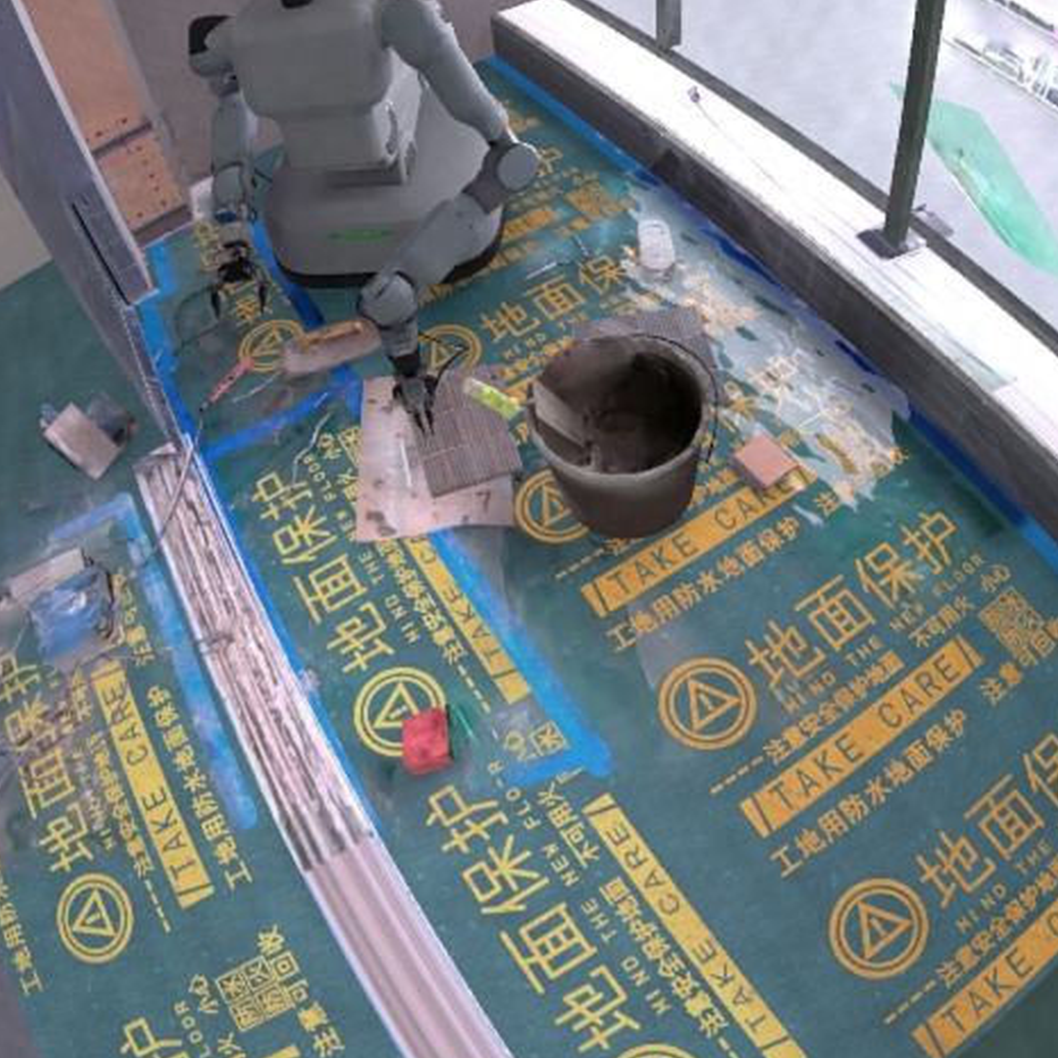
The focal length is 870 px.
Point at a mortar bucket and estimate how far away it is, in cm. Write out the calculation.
Position in the image: (607, 382)
Endpoints: (597, 533), (637, 334)
Apparent size = sqrt((637 - 597)^2 + (533 - 334)^2) = 203 px
Real size: about 38.3 cm
Distance = focal length * real size / apparent size = 870 * 38.3 / 203 = 164.1 cm
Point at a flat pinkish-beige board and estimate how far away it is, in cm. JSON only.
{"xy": [387, 518], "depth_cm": 172.6}
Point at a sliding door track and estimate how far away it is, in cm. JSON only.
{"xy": [416, 1015], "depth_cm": 118.1}
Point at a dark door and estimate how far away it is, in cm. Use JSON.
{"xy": [35, 205], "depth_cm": 138.4}
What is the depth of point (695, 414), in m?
1.618
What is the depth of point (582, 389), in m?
1.694
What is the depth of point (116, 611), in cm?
160.3
